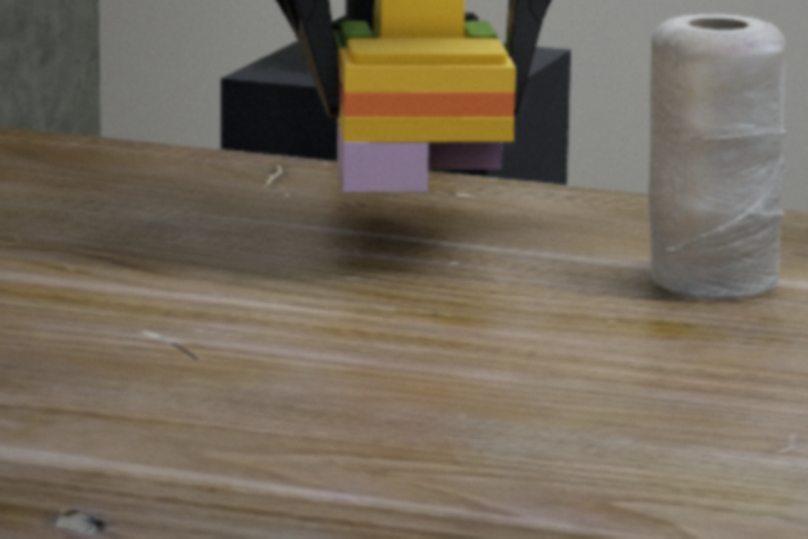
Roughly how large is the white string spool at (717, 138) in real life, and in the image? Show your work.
Real size: about 10.6 cm
Opposite edges: (715, 297), (720, 15)
Apparent size = sqrt((720 - 715)^2 + (297 - 15)^2) = 282 px
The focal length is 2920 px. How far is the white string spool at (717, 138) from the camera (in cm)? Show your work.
Distance from the camera = focal length * real size / apparent size = 2920 * 10.6 / 282 = 109.8 cm
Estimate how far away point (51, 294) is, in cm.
107.3
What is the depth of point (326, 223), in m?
1.180
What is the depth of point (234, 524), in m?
0.850
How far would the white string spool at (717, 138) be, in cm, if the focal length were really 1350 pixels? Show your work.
Distance from the camera = focal length * real size / apparent size = 1350 * 10.6 / 282 = 50.7 cm
